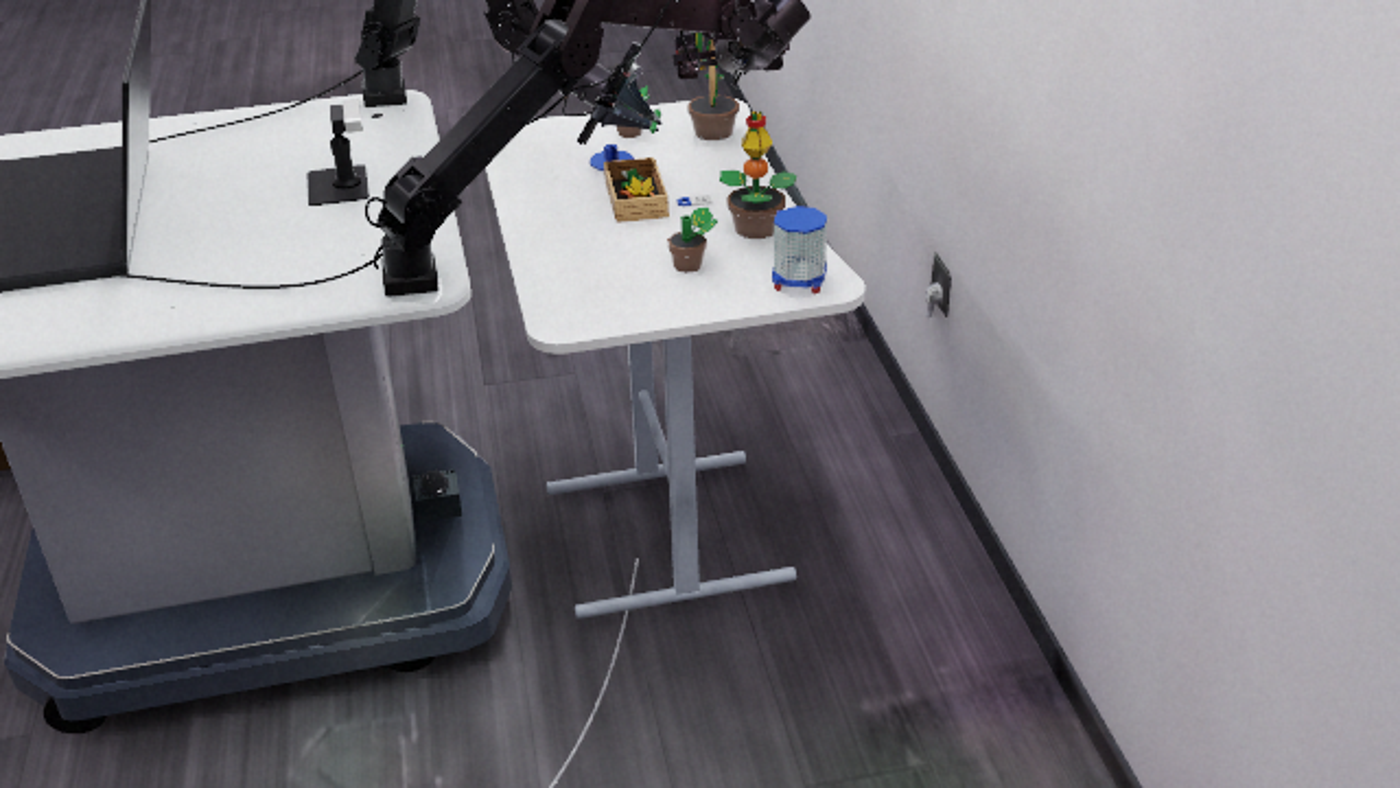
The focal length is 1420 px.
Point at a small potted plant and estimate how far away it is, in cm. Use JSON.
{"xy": [685, 239], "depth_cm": 197.6}
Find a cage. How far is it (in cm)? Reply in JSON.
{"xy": [806, 239], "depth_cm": 188.5}
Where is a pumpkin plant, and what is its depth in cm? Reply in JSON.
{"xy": [757, 200], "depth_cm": 200.1}
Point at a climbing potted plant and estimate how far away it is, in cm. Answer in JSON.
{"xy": [705, 114], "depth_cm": 231.2}
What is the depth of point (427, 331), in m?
3.14
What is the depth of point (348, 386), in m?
2.02
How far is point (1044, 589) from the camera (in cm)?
226.4
